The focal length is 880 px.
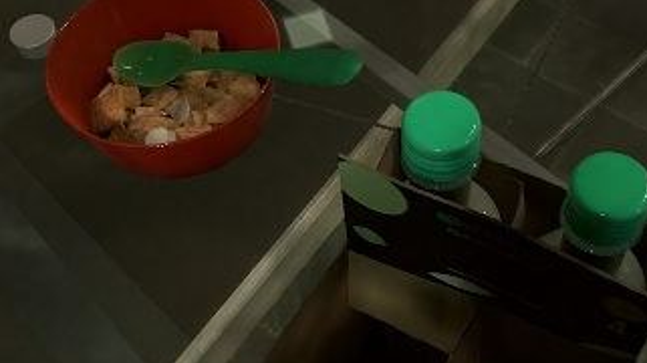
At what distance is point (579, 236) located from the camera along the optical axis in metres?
0.265

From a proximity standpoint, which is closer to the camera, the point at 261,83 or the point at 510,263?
the point at 510,263

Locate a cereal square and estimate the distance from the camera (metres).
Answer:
[109, 109], 0.485 metres

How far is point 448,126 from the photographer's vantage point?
0.897 ft

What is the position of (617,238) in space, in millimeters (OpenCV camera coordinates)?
(89, 17, 259)

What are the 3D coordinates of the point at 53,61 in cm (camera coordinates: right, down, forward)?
(-13.7, -6.1, 47.6)

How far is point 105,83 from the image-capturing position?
0.516m

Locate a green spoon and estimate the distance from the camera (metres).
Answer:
(309,65), 0.442 metres

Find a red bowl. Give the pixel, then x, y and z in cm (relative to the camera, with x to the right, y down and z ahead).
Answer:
[101,35], at (-12.0, -8.0, 50.5)

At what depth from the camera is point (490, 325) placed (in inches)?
12.30

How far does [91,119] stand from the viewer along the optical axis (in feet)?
1.599

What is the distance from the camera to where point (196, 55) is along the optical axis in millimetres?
485

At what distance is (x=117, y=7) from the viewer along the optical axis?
504mm

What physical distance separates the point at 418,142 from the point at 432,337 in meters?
0.107

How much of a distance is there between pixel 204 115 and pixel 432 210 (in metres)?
0.240

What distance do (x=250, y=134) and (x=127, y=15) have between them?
4.11 inches

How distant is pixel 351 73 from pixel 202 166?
9.6 cm

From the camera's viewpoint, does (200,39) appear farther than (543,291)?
Yes

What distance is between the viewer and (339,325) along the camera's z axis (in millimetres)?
360
